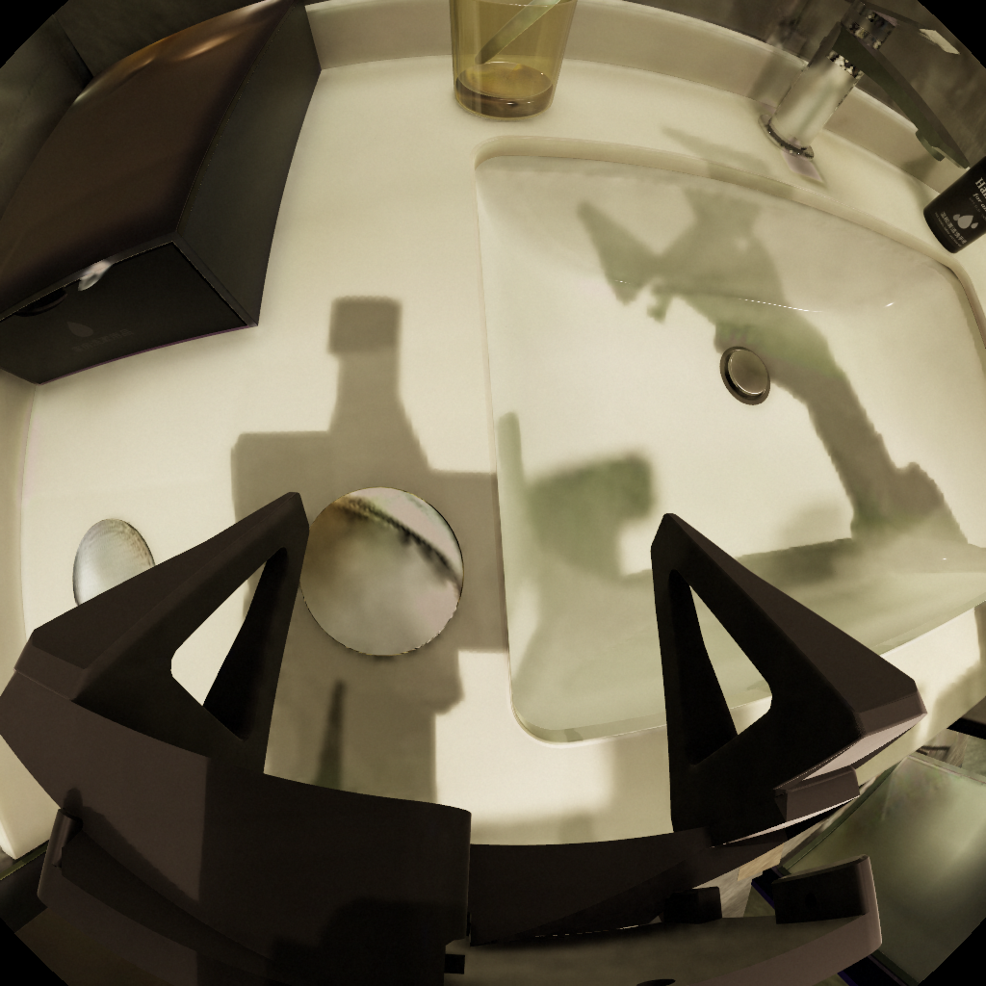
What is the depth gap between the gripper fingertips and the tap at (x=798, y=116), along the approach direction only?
10.4 inches
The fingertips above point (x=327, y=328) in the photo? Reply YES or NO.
NO
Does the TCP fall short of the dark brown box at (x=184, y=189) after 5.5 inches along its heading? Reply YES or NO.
NO
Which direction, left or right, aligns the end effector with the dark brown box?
left
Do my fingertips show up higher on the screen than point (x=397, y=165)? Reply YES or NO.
NO
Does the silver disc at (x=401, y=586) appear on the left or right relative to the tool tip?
left
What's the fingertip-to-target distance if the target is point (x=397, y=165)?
8.8 inches
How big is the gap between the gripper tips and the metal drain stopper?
15.3 inches
